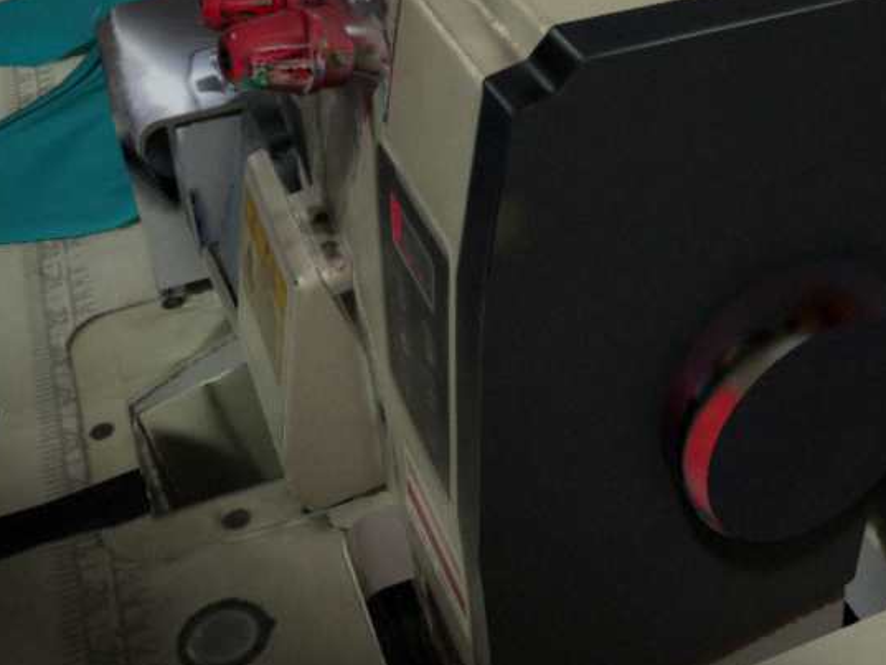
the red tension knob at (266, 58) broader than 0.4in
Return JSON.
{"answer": true}
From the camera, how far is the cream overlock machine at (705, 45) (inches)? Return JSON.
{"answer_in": 9.8}
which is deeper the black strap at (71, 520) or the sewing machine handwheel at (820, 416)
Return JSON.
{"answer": "black strap"}
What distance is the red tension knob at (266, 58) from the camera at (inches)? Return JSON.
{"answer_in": 11.6}
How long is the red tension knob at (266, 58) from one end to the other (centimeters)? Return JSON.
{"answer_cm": 3.3}
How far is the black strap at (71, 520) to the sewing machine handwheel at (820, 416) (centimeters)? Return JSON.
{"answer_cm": 26.5}
